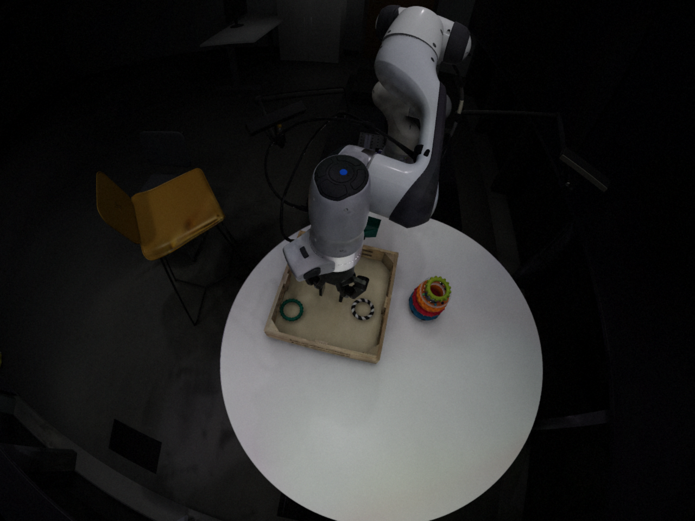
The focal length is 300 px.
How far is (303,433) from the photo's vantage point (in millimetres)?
607

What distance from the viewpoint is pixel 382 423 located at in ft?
2.07

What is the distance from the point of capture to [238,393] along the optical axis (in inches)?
25.18

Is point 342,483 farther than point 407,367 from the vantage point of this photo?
No

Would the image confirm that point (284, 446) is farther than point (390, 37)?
Yes

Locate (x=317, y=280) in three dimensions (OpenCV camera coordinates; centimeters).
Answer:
(-6.2, 4.2, 62.2)

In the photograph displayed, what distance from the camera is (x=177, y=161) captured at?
1699 mm

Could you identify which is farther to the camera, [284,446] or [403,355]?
[403,355]

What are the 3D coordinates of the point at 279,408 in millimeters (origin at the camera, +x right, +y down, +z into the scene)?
(-162, 354, 632)

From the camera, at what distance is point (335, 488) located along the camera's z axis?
54.5 centimetres

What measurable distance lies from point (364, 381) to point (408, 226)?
422 millimetres

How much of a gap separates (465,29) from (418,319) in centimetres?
71.8

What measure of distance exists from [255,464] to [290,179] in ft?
2.15

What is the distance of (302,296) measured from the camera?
77.8 cm

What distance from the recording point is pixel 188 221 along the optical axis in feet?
4.03

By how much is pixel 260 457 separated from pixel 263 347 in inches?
10.99

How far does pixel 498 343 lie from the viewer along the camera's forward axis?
2.449 ft

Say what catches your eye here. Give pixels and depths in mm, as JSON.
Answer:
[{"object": "grey chair", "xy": [165, 151], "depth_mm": 1642}, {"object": "yellow chair", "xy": [178, 222], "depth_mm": 1220}]
